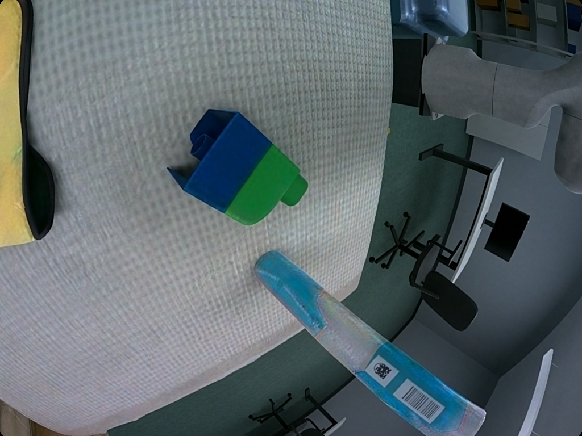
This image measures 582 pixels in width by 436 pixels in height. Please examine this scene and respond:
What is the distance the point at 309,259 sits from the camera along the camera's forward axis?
0.375 m

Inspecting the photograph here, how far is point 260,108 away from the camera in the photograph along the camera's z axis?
0.735 ft

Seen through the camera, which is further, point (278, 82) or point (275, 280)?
point (275, 280)

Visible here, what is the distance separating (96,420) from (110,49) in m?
0.524

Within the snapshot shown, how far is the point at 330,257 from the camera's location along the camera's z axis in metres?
0.410

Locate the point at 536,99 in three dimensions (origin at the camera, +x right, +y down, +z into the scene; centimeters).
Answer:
(39.0, -18.8, 22.4)

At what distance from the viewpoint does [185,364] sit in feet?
1.004

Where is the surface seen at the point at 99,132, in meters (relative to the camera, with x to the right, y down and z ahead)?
(-0.148, -0.066, 0.145)

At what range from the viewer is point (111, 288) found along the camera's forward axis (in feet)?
0.650

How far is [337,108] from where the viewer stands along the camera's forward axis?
28.0cm

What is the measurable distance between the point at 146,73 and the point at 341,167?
262 millimetres

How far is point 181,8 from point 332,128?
0.705ft

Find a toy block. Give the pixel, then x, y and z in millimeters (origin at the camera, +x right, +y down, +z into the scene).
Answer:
(240, 141), at (-34, -52, 163)

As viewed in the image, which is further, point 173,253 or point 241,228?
point 241,228

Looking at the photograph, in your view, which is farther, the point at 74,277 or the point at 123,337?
the point at 123,337

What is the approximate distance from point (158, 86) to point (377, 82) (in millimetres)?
279

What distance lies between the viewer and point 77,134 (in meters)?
0.133

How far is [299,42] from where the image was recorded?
0.699 feet
